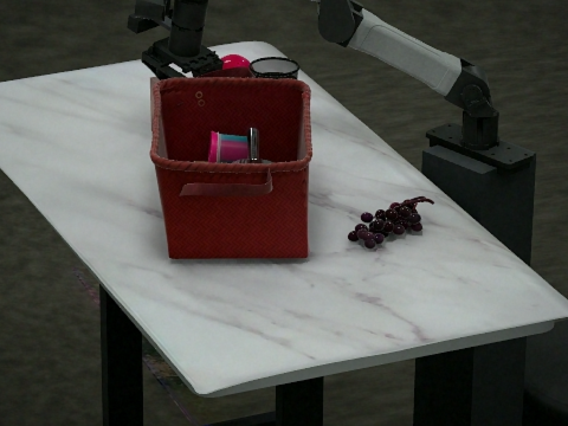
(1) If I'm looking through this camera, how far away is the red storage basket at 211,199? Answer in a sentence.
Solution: It's roughly 397 centimetres from the lens.
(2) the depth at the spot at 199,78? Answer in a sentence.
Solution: Its depth is about 426 centimetres.
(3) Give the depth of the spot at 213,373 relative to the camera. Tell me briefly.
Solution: 368 centimetres from the camera.
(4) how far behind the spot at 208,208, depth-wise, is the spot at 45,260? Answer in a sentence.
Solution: My estimate is 173 centimetres.
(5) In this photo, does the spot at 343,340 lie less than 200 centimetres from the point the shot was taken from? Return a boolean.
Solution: false
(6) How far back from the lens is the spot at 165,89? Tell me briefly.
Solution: Maybe 426 centimetres.
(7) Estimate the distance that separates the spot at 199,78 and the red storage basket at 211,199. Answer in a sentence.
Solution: My estimate is 36 centimetres.
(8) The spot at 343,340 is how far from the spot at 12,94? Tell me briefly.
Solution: About 114 centimetres.
